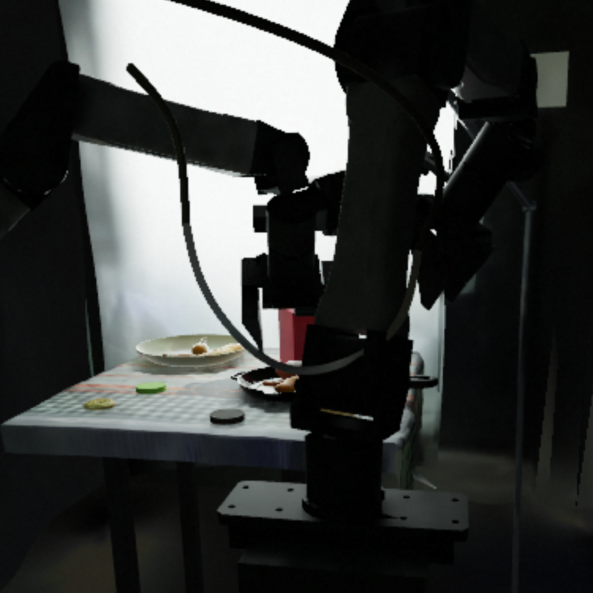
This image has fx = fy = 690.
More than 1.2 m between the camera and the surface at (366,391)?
No.
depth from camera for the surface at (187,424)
Approx. 0.839 m.
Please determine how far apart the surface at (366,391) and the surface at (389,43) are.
Approx. 0.268 m.
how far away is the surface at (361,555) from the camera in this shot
Approx. 0.504 m.
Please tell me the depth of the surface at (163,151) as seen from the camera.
Approx. 0.722 m.
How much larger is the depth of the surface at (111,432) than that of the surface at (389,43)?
Approx. 0.274 m.
